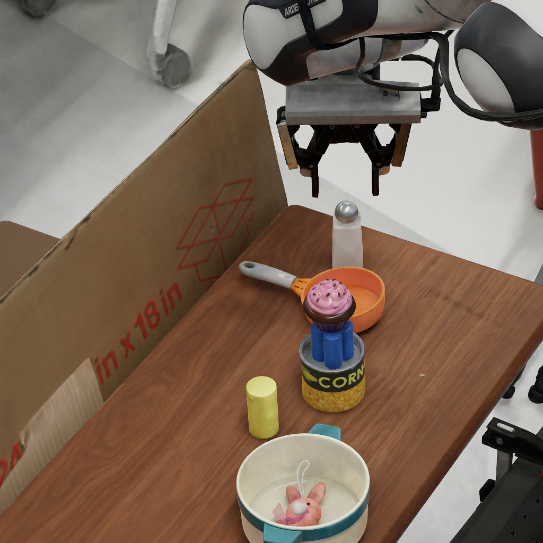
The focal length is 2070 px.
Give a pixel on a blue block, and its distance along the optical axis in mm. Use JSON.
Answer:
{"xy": [330, 352], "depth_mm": 2054}

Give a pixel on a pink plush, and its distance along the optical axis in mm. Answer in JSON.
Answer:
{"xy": [311, 510], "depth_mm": 1952}

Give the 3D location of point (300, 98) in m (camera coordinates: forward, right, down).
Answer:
(2.037, 0.028, -0.170)

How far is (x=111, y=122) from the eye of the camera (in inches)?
149.53

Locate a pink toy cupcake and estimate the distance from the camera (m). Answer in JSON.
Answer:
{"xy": [323, 309], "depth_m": 2.023}

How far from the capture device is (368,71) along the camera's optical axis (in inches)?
82.11

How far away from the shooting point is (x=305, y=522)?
6.305 ft

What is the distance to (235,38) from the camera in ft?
13.106

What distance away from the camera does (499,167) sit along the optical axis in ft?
11.945

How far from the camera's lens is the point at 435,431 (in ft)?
6.779

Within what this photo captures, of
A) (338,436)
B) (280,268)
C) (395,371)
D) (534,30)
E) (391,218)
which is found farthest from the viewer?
(391,218)

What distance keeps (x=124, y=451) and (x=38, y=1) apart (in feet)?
7.025

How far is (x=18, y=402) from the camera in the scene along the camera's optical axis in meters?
2.047

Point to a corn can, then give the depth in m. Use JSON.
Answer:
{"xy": [331, 399], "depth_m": 2.080}

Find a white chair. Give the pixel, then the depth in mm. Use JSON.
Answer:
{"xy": [171, 68], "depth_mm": 3840}

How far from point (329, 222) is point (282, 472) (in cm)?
41.3

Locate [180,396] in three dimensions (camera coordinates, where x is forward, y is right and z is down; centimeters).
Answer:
(212.3, -9.4, 12.8)

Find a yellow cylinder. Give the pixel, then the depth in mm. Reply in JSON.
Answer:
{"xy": [268, 421], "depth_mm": 2053}

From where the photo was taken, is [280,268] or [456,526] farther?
[456,526]

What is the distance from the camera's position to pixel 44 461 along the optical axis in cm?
210.0

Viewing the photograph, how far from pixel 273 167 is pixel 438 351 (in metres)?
0.342

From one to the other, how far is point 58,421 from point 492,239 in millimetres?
1515

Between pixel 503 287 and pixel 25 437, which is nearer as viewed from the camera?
pixel 25 437
